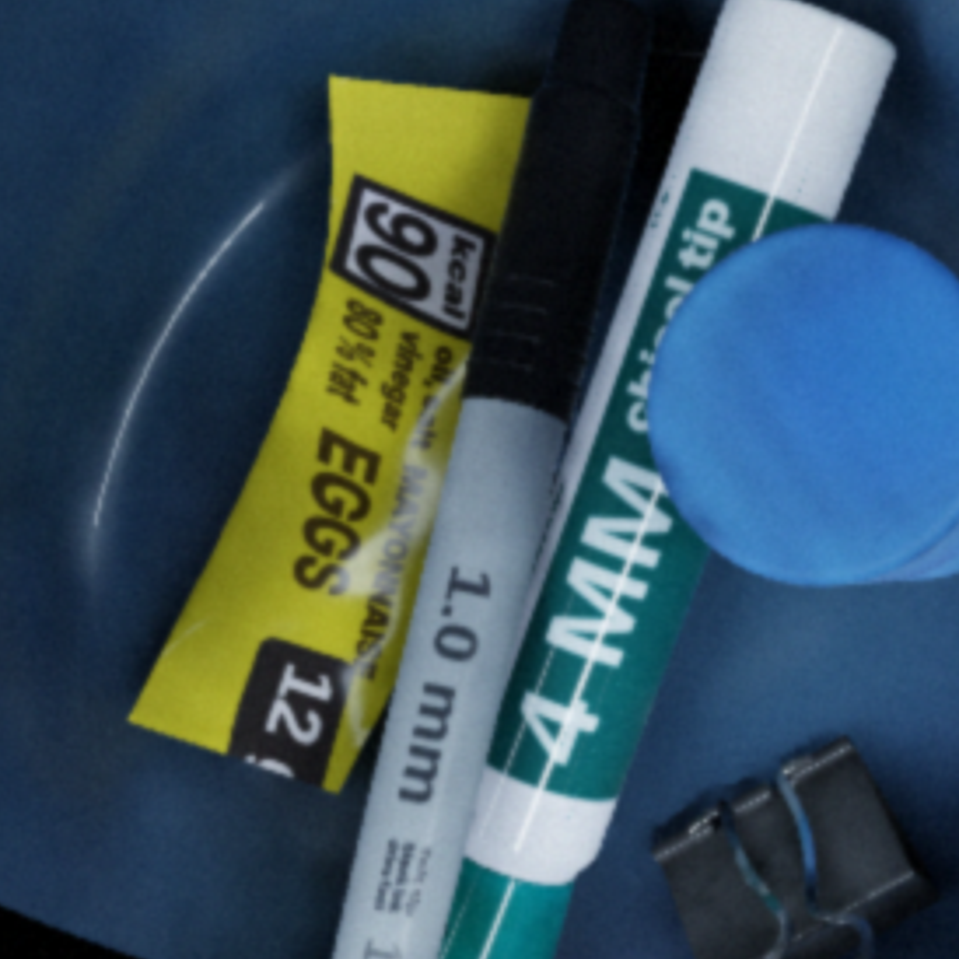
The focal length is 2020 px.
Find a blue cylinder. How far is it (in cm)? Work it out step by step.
Pixel: (792, 418)
Endpoints: (850, 224), (850, 584)
Span in pixels = 584 - 224 = 360 px
Real span: about 2.8 cm
Depth = focal length * real span / span in pixels = 2020 * 2.8 / 360 = 15.7 cm
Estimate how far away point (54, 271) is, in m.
0.226
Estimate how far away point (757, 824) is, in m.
0.220
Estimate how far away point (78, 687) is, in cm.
23.8
